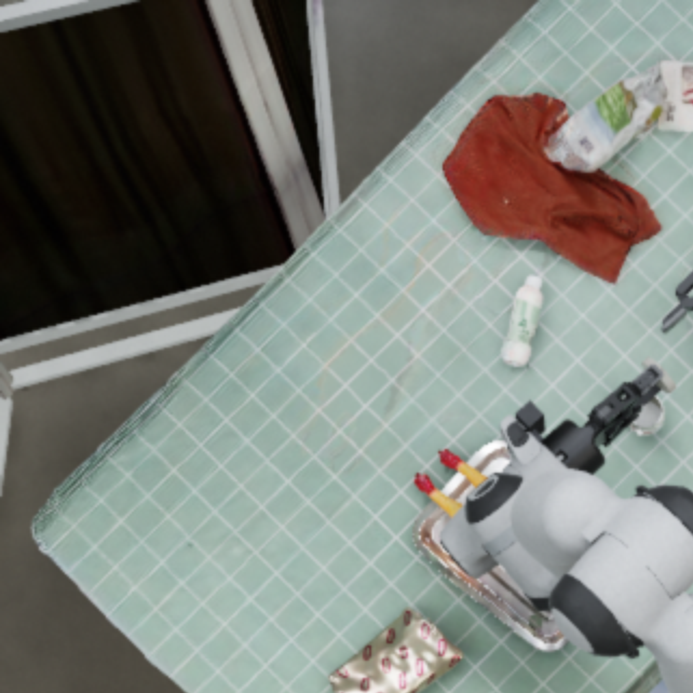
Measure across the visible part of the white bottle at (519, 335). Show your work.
True span ~ 10.5 cm
Edge pixels: (512, 364), (533, 287)
Span in pixels = sqrt((533 - 512)**2 + (364 - 287)**2) = 80 px
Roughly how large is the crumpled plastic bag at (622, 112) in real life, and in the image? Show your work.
True span ~ 18.0 cm
Edge pixels: (558, 161), (664, 81)
Span in pixels = sqrt((664 - 558)**2 + (161 - 81)**2) = 133 px
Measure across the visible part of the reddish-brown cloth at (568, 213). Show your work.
True span ~ 28.3 cm
Edge pixels: (473, 117), (621, 266)
Span in pixels = sqrt((621 - 473)**2 + (266 - 117)**2) = 210 px
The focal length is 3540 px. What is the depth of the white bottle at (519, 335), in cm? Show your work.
Distance from the camera = focal length * true span / span in pixels = 3540 * 10.5 / 80 = 464.6 cm
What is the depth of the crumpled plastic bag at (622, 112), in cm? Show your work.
Distance from the camera = focal length * true span / span in pixels = 3540 * 18.0 / 133 = 479.1 cm
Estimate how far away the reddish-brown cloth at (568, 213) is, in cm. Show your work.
Distance from the camera = focal length * true span / span in pixels = 3540 * 28.3 / 210 = 477.1 cm
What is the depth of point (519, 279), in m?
4.653
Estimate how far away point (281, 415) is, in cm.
463.0
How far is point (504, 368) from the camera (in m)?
4.631
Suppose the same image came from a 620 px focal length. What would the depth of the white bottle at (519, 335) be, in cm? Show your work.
Distance from the camera = focal length * true span / span in pixels = 620 * 10.5 / 80 = 81.4 cm
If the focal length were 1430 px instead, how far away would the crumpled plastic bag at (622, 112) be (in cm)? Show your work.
Distance from the camera = focal length * true span / span in pixels = 1430 * 18.0 / 133 = 193.5 cm
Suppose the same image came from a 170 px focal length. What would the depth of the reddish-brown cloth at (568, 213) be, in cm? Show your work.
Distance from the camera = focal length * true span / span in pixels = 170 * 28.3 / 210 = 22.9 cm
